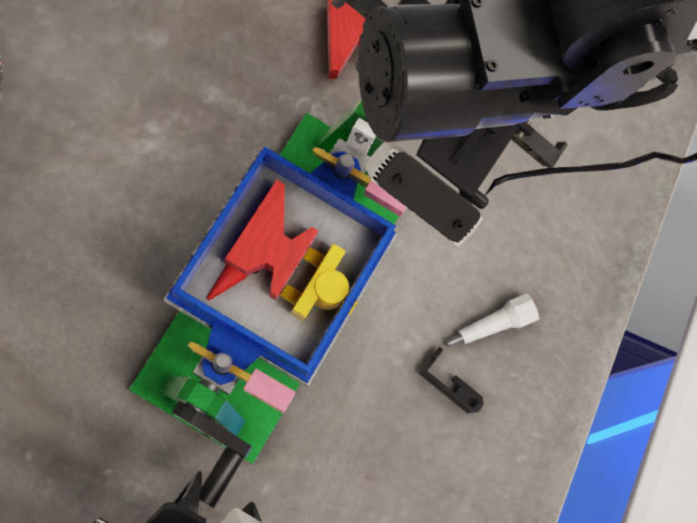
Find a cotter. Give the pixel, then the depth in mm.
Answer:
(266,389), 613 mm

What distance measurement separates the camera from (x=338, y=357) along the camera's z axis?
72.9 centimetres

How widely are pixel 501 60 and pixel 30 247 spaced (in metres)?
0.427

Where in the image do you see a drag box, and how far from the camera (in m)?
[334,195], 0.639 m

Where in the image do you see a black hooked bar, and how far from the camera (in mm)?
(465,396), 725 mm

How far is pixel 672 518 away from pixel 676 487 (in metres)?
0.023

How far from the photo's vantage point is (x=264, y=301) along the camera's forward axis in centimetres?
64.3

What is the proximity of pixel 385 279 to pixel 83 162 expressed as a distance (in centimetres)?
24.8

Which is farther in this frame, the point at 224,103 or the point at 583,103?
the point at 224,103

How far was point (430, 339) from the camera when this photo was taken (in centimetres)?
74.2

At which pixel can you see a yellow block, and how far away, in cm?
(322,286), 62.8 cm

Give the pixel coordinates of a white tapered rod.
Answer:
(516, 312)

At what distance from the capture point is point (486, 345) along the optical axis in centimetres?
74.6

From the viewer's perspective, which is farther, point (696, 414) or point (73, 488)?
point (696, 414)

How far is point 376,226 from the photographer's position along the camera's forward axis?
0.650 metres

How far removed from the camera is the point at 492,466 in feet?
2.383

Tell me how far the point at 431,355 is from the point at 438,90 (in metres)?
0.341

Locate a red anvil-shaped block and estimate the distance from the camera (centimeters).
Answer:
(240, 262), 62.7 centimeters

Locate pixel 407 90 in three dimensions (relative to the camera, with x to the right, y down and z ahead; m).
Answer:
(0.026, -0.075, 0.425)

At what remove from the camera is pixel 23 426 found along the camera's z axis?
0.688 m

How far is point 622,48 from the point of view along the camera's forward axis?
39.5 cm

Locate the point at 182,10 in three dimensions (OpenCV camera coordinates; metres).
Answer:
(-0.133, -0.201, 0.773)
